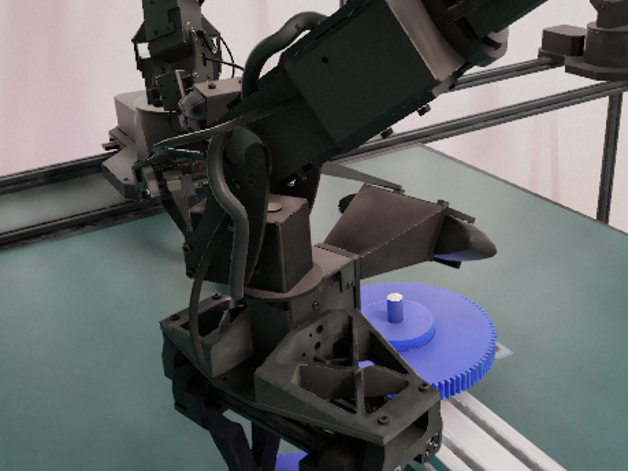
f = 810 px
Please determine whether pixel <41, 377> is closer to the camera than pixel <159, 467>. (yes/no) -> No.
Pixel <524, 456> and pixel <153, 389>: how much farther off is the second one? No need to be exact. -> ~5 in.
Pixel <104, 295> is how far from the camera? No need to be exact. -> ~32 in.
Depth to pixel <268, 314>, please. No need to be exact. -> ~15 in.
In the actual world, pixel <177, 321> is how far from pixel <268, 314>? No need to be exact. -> ~3 in.
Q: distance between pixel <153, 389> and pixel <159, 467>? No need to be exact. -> ~4 in.
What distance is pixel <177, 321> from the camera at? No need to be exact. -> ~17 in.
